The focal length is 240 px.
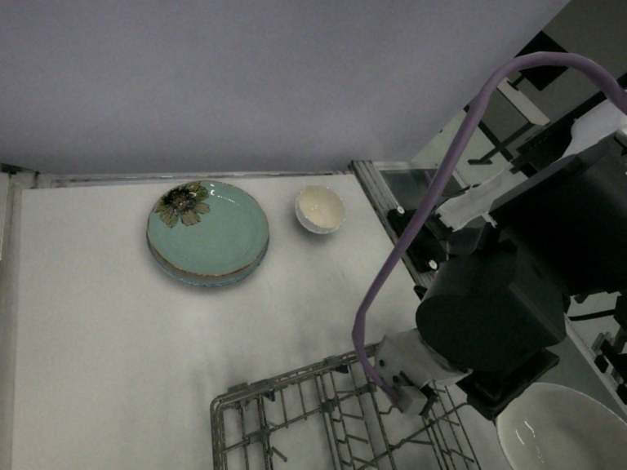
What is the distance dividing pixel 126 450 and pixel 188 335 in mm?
138

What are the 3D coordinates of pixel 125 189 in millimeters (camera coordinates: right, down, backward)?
(-350, -84, -437)

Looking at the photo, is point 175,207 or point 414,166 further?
point 414,166

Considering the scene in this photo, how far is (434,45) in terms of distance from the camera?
1.659 ft

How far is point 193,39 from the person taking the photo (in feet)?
1.127

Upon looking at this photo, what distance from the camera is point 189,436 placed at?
1.034ft

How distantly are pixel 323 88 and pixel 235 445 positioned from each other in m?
0.622

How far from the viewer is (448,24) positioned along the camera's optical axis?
476mm

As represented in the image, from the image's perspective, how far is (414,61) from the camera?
523 millimetres

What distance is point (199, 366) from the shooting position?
0.355 meters

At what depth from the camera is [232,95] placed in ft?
1.432

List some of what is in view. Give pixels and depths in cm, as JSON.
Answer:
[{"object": "white bowl", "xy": [311, 200], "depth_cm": 57.8}, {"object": "pale green plate", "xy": [180, 237], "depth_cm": 41.1}, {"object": "grey wire dish rack", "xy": [245, 396], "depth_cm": 22.6}]

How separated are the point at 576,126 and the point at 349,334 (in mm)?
447

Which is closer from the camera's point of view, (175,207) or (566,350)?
(175,207)

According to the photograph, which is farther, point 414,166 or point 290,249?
point 414,166

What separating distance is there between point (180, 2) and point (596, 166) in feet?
1.504

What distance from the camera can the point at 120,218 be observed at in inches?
16.16

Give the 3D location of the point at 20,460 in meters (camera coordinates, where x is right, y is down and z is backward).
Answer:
(-0.318, 0.245, -0.255)
